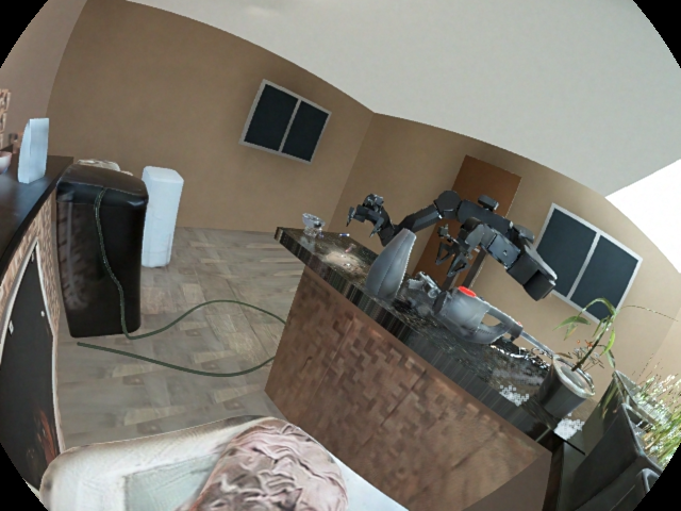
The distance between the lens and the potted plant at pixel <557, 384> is 41.7 cm.
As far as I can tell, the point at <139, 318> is 129.7 cm from the camera.
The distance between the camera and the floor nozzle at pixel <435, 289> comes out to 80.1 cm.
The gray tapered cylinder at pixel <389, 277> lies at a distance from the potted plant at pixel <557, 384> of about 51.8 cm.
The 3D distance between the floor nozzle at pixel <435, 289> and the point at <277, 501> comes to 71.6 cm.
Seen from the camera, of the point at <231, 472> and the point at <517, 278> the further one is the point at <517, 278>.
